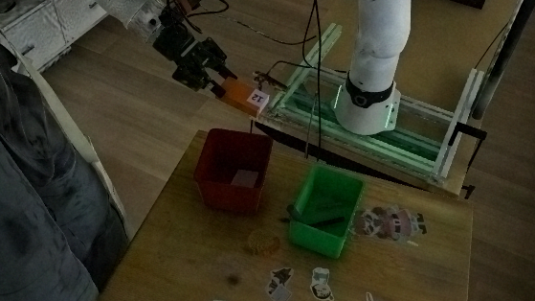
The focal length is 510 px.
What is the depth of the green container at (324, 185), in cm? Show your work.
Actual size: about 15.5 cm
Edges: (309, 249), (338, 171)
Size in the image = sqrt((338 - 309)^2 + (249 - 171)^2) = 83 px
Depth = focal length * actual size / size in the image = 510 * 15.5 / 83 = 95.2 cm
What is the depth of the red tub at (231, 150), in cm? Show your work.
Actual size: about 15.4 cm
Edges: (222, 208), (239, 131)
Size in the image = sqrt((239 - 222)^2 + (208 - 131)^2) = 79 px
Depth = focal length * actual size / size in the image = 510 * 15.4 / 79 = 99.4 cm
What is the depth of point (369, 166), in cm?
138.5
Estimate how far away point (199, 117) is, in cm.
248.5
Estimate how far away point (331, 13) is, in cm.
183.3
